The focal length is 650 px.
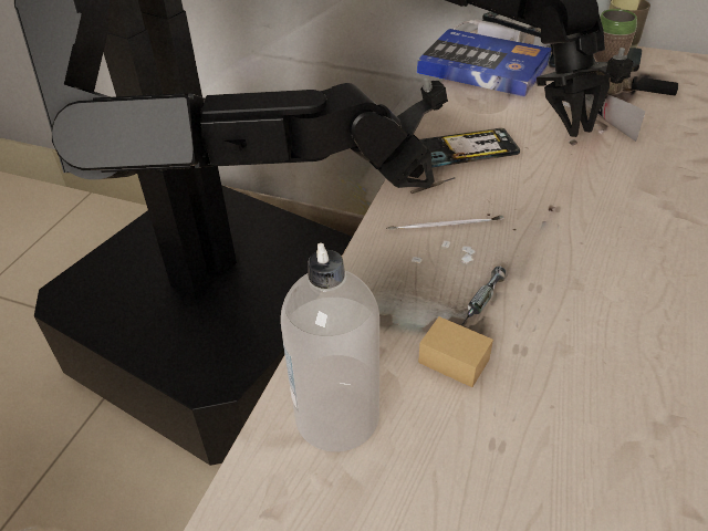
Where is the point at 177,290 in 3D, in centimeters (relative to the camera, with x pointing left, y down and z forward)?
(41.2, 5.8, 152.0)

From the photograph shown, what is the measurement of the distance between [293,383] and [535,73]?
0.834 m

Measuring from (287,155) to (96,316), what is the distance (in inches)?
34.01

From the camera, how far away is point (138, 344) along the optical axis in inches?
55.13

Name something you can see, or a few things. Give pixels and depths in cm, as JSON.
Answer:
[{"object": "opened smartphone", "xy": [454, 155], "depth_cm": 101.7}, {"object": "white block", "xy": [501, 31], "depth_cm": 127.8}, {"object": "clear bottle", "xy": [349, 344], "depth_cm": 54.0}, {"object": "grey glue tube", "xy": [631, 124], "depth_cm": 104.1}, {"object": "small tan block", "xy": [456, 346], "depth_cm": 69.8}, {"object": "blue screwdriver set box", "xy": [487, 68], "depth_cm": 118.8}]

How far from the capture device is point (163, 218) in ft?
4.469

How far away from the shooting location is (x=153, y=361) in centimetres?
136.6

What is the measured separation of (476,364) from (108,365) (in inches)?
38.17

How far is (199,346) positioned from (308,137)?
743 mm

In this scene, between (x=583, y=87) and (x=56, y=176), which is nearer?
(x=583, y=87)

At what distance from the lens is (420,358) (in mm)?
719

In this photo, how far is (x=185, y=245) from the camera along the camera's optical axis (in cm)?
139.5

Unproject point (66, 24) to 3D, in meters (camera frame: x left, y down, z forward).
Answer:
(0.332, -0.279, 0.754)

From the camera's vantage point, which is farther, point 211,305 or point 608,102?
point 211,305

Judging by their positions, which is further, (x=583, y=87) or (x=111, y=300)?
(x=111, y=300)

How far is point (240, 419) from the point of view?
52.39 inches

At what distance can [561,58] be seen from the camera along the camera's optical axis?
3.217 feet

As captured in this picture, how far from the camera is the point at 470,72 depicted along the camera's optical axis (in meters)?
1.184
